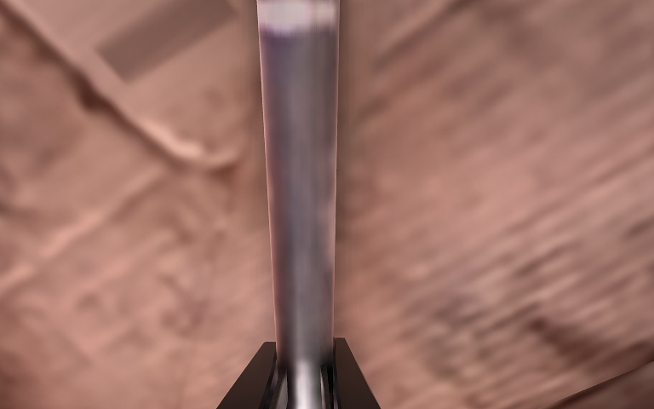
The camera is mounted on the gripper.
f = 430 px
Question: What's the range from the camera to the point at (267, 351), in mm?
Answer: The camera is 97 mm from the point at (267, 351).

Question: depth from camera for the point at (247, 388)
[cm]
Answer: The point at (247, 388) sits about 8.1 cm away.

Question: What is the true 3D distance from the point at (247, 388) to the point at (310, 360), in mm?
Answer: ~13 mm

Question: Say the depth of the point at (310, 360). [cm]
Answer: Estimated at 8.6 cm.

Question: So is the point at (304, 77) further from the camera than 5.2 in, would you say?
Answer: No.

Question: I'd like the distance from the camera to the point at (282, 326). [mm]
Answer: 84 mm.

